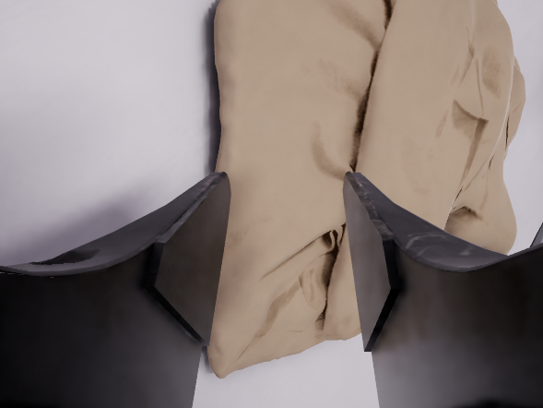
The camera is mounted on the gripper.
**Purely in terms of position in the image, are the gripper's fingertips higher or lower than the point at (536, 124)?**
Lower.

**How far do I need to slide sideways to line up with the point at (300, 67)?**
7 millimetres to the right.

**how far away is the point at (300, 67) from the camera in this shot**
230 millimetres.

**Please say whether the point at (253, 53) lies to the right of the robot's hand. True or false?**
False.

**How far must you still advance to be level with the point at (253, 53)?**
89 millimetres.

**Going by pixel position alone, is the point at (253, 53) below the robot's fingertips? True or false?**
False.

